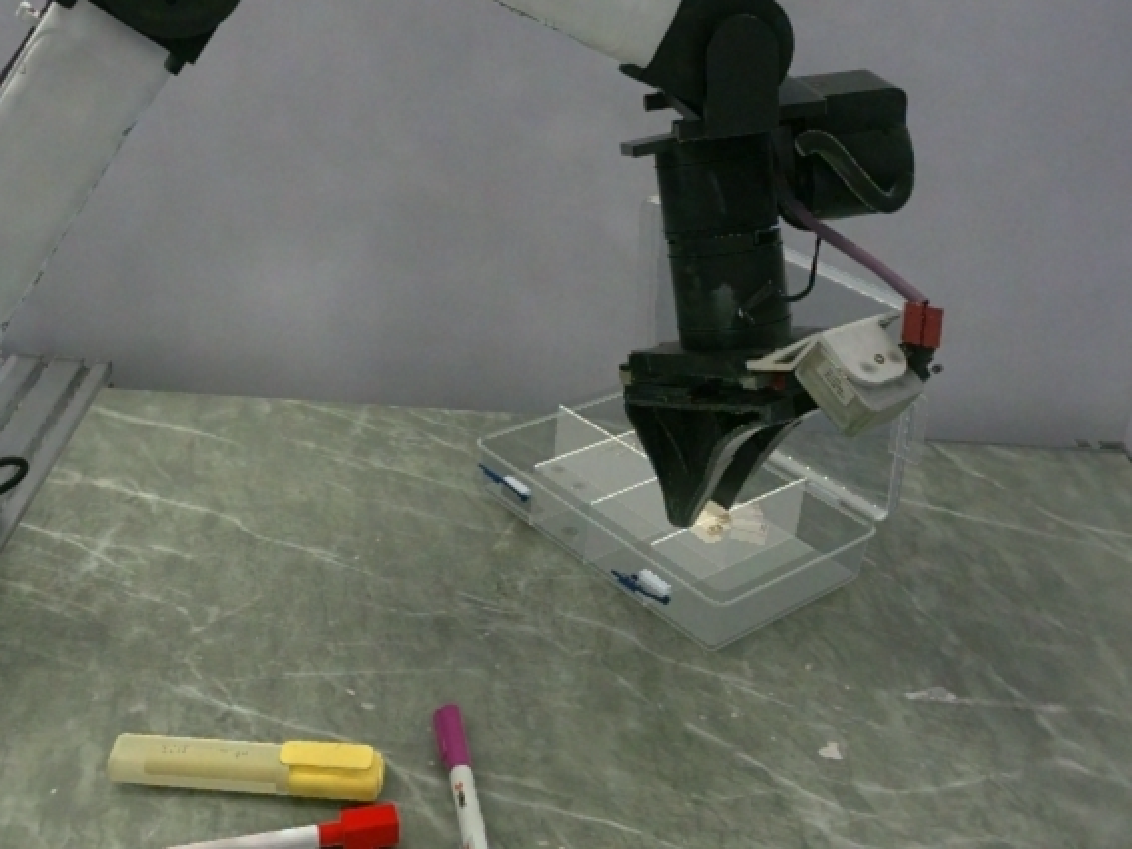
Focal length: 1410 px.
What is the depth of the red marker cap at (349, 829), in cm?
58.2
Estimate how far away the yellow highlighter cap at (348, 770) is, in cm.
61.5
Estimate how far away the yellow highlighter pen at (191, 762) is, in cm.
61.4
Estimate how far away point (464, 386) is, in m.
0.992
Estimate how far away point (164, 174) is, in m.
0.924
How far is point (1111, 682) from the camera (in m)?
0.741
